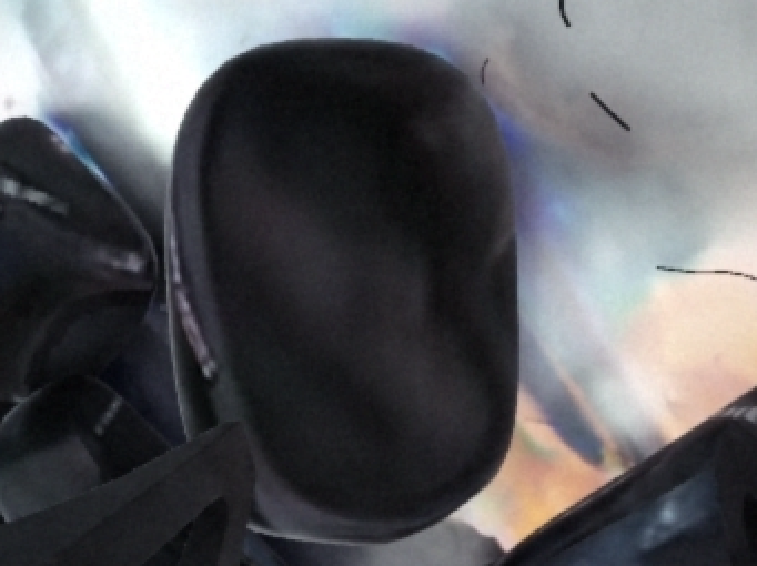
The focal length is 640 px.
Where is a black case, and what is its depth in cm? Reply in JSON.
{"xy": [298, 214], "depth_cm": 12.0}
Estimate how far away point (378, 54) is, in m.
0.121
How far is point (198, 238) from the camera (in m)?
0.123
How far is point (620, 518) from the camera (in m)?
0.146
